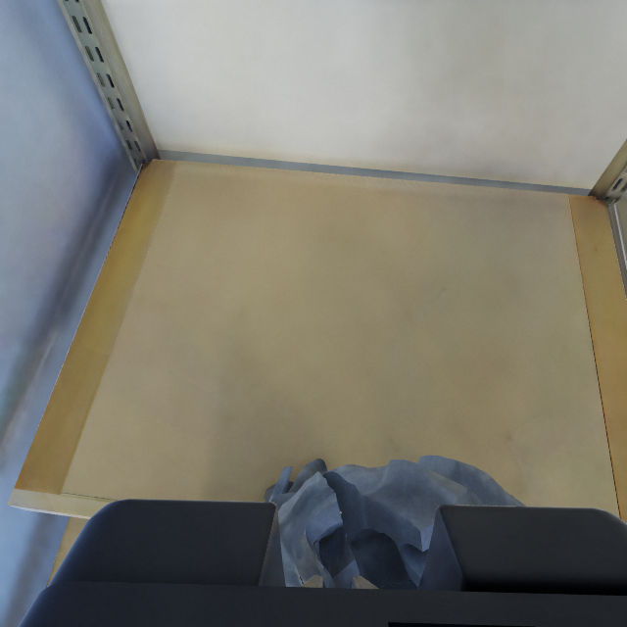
Operator: From the camera's viewpoint, is the point at (x=286, y=565) closer in than the point at (x=175, y=105)? (yes/no)
Robot: yes
Operator: From the camera's viewpoint, is the point at (x=375, y=296) closer in than the point at (x=589, y=450)? (yes/no)
Robot: no
Operator: From the camera's viewpoint, is the point at (x=552, y=258) closer in than the point at (x=302, y=421)? (yes/no)
Robot: no
